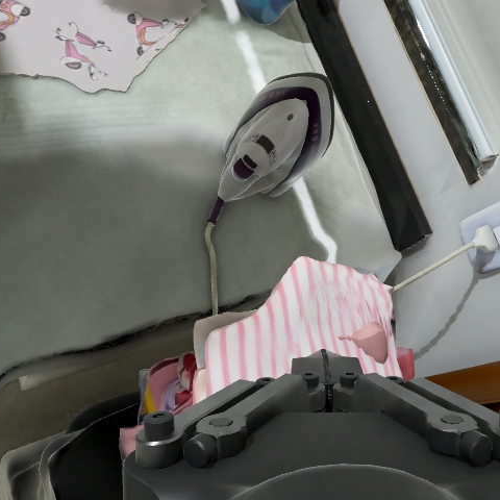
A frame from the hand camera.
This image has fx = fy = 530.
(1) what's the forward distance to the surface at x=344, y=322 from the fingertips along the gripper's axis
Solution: ~14.2cm
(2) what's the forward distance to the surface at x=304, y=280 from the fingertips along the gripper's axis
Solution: ~12.3cm
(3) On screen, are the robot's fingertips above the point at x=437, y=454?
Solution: yes
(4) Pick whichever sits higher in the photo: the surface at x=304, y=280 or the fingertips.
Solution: the surface at x=304, y=280
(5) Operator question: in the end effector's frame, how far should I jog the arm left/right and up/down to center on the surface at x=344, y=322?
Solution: right: 2.0cm, down: 2.1cm
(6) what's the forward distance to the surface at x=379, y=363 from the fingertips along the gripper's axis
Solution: ~14.9cm
